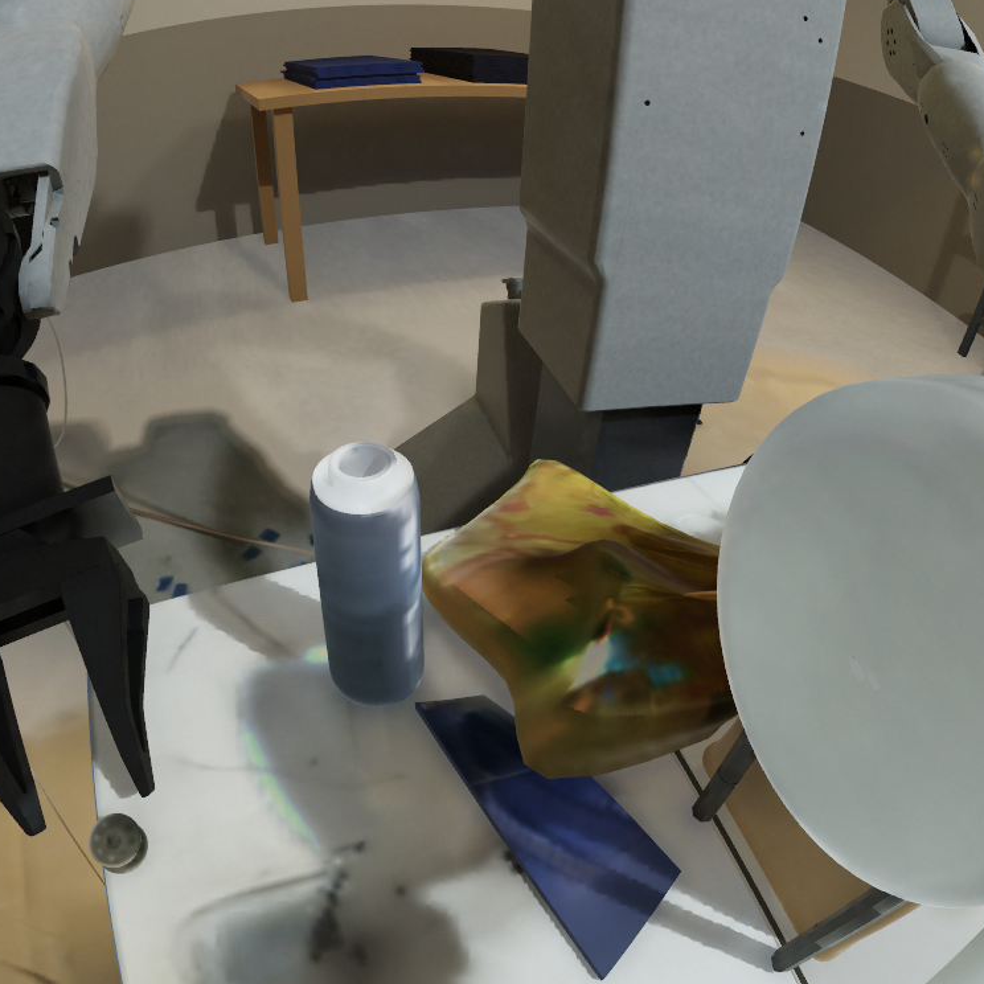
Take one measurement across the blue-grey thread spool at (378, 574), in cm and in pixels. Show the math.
Physical span: about 3.6 cm
Edges: (317, 576), (421, 573)
Span in pixels = sqrt((421 - 317)^2 + (576 - 573)^2) = 104 px
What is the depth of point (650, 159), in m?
0.352
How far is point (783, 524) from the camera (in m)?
0.102
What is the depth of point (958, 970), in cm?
6.5
